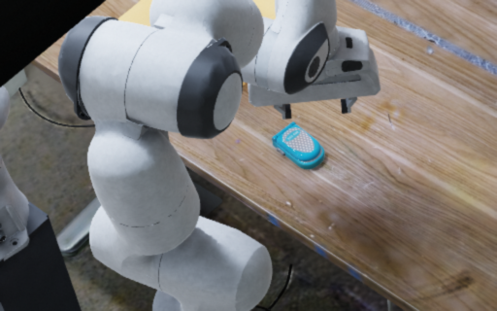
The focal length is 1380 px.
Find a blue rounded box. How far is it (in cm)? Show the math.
Pixel: (284, 143)
Edge pixels: (279, 132), (320, 163)
Apparent span = √((320 − 279)² + (163 − 132)²) = 51 px
Physical span ≈ 9.0 cm
Distance = focal length × physical span / apparent span = 1380 × 9.0 / 51 = 243.5 cm
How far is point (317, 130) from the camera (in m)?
2.373
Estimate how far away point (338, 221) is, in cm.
225.0
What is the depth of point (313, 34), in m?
1.910
